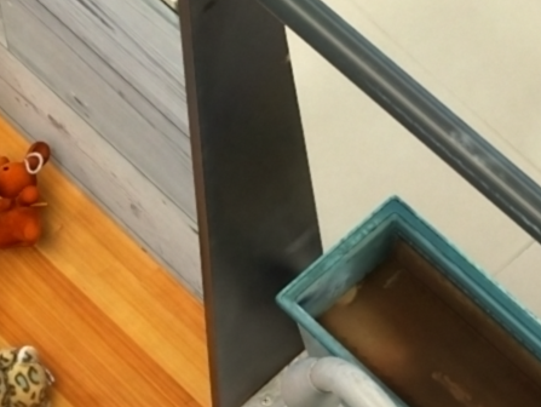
How far back from the lens is the leopard print plush located at (0, 397)? Report lengths in centimeters. Format: JSON
Answer:
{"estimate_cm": 166}
I'd like to know how much farther the orange plush toy located at (15, 230) is than the point at (159, 44) from where the camera is. Report lengths in centimeters. Format: JSON
Answer:
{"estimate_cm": 30}
Need depth of the gray faucet spout located at (320, 387) from the camera. Report lengths in centimeters. Format: JSON
Answer:
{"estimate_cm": 148}
